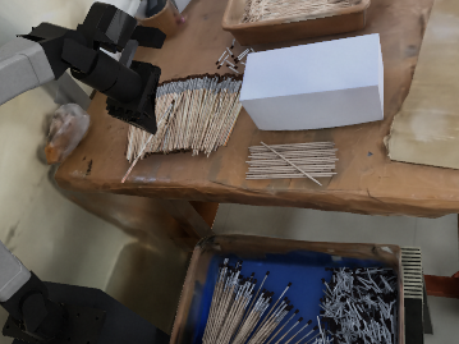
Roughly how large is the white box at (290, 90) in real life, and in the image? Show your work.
Actual span ≈ 23.5 cm
Edges: (239, 98), (383, 76)
Apparent span = √((383 - 239)² + (98 - 76)²) = 146 px
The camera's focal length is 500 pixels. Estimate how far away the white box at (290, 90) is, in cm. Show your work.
Depth = focal length × actual span / apparent span = 500 × 23.5 / 146 = 80.5 cm
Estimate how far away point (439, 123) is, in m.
0.79
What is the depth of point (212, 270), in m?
1.07
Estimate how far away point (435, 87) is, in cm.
83.0
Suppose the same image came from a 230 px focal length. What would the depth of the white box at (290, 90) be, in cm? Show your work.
Depth = focal length × actual span / apparent span = 230 × 23.5 / 146 = 37.0 cm
